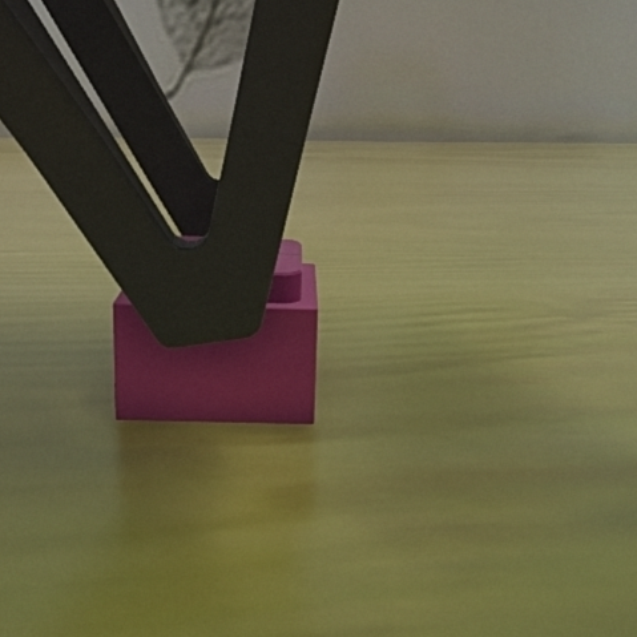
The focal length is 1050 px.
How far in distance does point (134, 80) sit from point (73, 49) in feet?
0.04

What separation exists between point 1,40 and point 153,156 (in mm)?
72

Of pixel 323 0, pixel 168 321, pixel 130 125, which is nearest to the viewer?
pixel 323 0

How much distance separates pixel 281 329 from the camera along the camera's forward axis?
0.538 feet

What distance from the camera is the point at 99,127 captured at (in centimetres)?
13.8

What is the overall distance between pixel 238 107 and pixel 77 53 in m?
0.07

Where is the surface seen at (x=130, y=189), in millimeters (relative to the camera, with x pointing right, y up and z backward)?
(-25, 17, -140)

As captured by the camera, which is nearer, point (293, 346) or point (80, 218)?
point (80, 218)

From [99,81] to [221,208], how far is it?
2.70 inches

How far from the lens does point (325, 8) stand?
128 millimetres

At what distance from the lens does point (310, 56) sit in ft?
0.43

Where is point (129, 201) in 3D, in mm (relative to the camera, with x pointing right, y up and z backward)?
(-25, 16, -140)

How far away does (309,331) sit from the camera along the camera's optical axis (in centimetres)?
16.4

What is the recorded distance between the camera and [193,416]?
168 mm

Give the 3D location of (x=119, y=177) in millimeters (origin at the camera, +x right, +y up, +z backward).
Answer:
(-26, 18, -139)

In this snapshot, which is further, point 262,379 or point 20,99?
point 262,379

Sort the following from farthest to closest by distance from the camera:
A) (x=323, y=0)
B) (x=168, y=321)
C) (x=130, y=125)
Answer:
1. (x=130, y=125)
2. (x=168, y=321)
3. (x=323, y=0)

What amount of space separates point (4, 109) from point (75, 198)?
1.4cm

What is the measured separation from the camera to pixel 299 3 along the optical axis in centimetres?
12.7

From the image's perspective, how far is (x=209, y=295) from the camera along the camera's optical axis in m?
0.15

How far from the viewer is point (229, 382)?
16.6cm

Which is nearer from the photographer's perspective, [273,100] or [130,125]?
[273,100]
